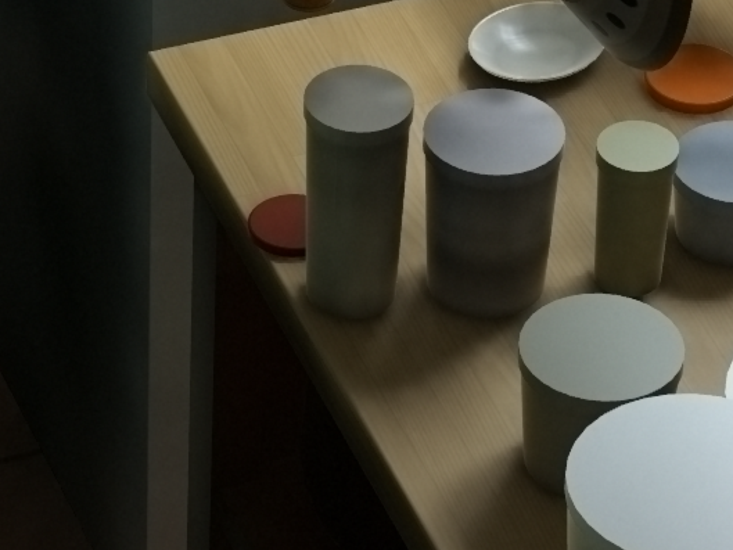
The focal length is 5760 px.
The z-distance from the camera to the tub at 500,219 is 4.41 metres.
As the crow flies, the surface at 672,309 to the tub at 500,219 is 0.18 metres.
Between the surface at 236,247 and the surface at 110,437, the object deeper in the scene is the surface at 110,437.
The Euclidean distance from the small white dish at 535,38 to the surface at 711,122 measures 0.17 metres.
